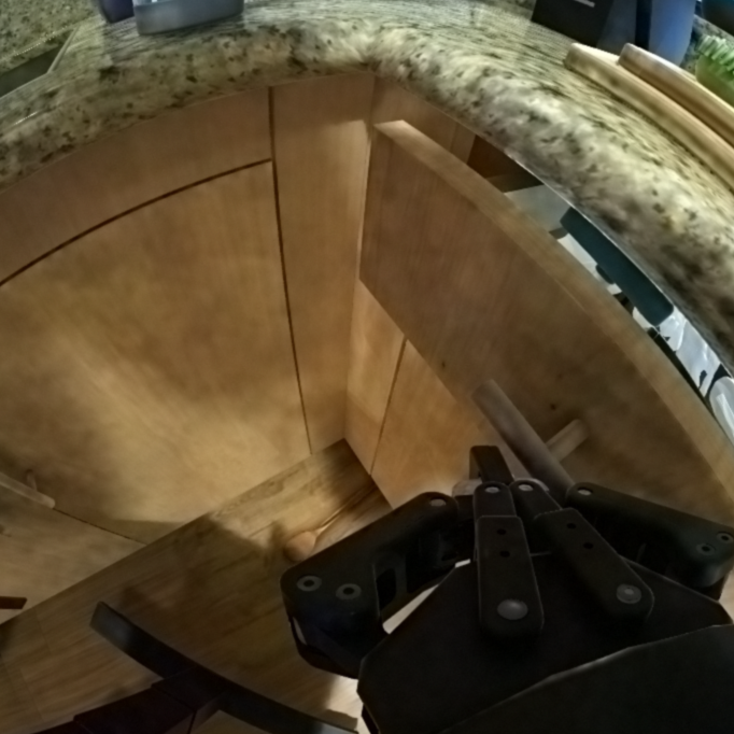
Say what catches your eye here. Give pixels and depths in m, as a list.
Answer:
- cabinet door (118, 420): 0.386 m

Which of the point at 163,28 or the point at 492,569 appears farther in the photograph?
the point at 163,28

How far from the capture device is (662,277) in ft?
0.391

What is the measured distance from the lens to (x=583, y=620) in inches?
2.38

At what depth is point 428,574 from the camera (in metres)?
0.111

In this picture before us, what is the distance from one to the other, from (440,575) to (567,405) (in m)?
0.086

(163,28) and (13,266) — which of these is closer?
(163,28)

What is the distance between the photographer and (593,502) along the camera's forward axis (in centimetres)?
10.1

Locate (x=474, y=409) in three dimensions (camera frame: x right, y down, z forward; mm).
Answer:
(60, 23, 218)

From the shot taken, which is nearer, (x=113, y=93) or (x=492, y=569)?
(x=492, y=569)

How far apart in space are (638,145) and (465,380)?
0.146m

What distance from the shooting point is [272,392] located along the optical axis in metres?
0.537

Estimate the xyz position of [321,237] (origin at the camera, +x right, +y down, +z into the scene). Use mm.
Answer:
(-44, -122, 366)

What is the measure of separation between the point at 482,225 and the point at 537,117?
5.5 cm

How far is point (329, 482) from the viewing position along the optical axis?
88.8 centimetres

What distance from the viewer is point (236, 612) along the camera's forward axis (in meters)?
0.715

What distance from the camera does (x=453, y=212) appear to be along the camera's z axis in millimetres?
161
